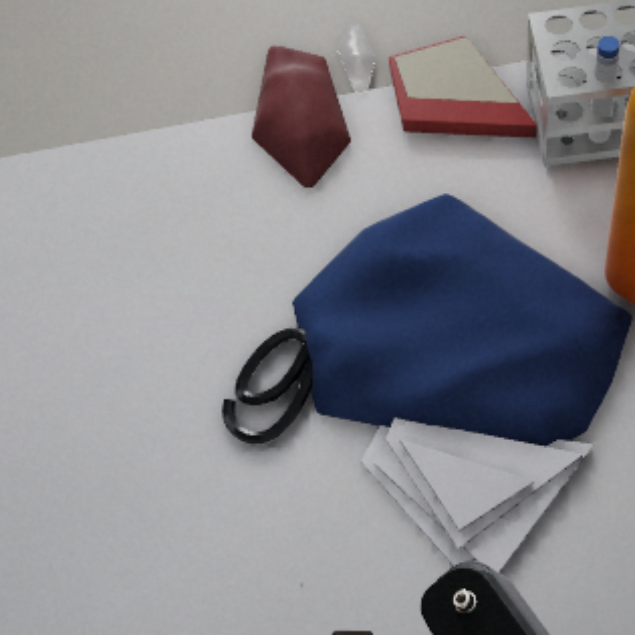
In this image, is the blue cloth at 452,301 narrower than 560 millimetres?
A: No B: Yes
Answer: B
Need the farther of the test tube rack at 547,71 and the napkin at 515,523 from the camera.
A: the test tube rack B: the napkin
Answer: A
Can you tell how far the blue cloth at 452,301 is from the camera?
A: 1172 millimetres B: 758 millimetres
Answer: B
Estimate how far from the lens the test tube at 603,55 is.
A: 1374 millimetres B: 422 millimetres C: 761 millimetres D: 233 millimetres
Answer: C
